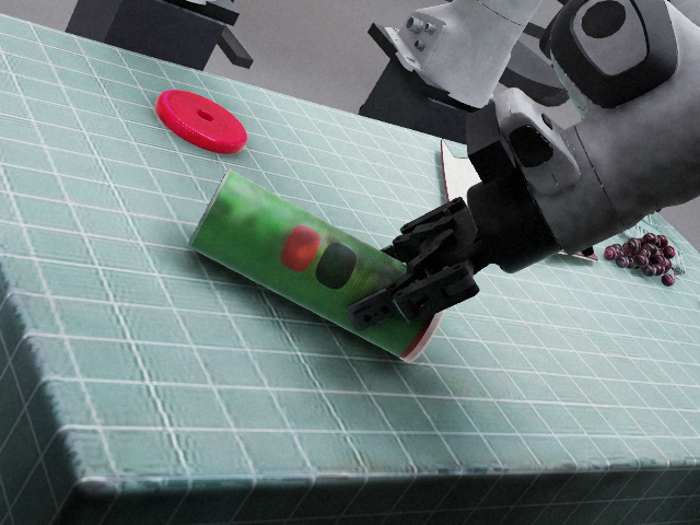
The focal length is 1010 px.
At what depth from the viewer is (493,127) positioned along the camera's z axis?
28.64 inches

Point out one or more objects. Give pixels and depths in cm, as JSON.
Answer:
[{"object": "green chips can", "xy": [249, 228], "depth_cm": 76.2}, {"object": "red round disc", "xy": [191, 125], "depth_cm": 96.0}]

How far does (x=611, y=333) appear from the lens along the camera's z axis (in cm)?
112.5

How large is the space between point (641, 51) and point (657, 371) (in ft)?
1.627

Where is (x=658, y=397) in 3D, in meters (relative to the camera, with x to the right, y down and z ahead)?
(0.321, 0.141, 1.046)

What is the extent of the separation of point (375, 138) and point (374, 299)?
0.513 metres

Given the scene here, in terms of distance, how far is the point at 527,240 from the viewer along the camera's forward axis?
739mm

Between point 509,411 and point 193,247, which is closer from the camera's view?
point 193,247

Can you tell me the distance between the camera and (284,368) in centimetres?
73.6

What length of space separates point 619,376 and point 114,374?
23.23 inches

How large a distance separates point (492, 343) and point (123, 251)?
14.61 inches

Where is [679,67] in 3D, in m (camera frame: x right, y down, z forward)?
(0.232, -0.137, 0.708)

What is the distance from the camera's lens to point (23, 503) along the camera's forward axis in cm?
59.0

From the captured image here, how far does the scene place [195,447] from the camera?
615 millimetres

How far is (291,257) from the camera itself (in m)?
0.767

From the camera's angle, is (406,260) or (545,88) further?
(545,88)

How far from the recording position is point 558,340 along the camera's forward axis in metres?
1.031

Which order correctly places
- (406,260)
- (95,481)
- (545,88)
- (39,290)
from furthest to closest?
(545,88), (406,260), (39,290), (95,481)
